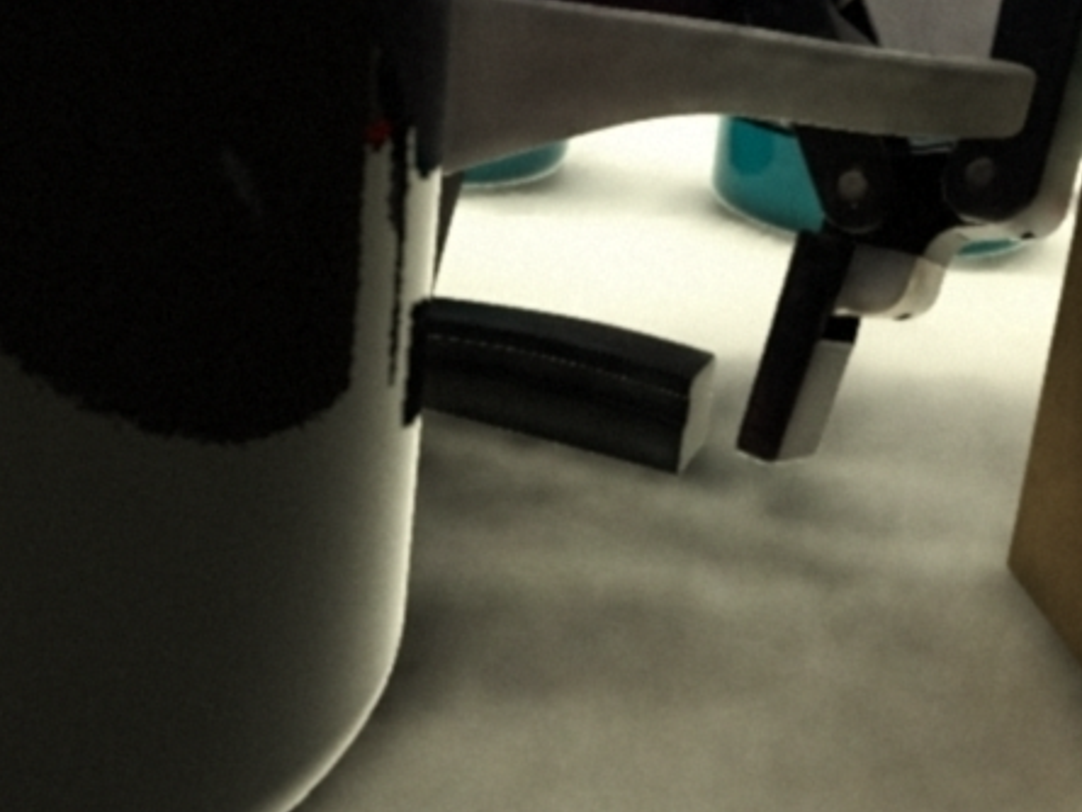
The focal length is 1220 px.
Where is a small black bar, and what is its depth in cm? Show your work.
Position in the image: (509, 390)
Endpoints: (548, 442), (581, 318)
Apparent size = sqrt((581 - 548)**2 + (442 - 318)**2) = 128 px
Real size ~ 2.3 cm
Distance = focal length * real size / apparent size = 1220 * 2.3 / 128 = 21.9 cm
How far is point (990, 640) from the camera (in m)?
0.169
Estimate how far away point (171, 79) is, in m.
0.077
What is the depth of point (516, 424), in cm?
21.3
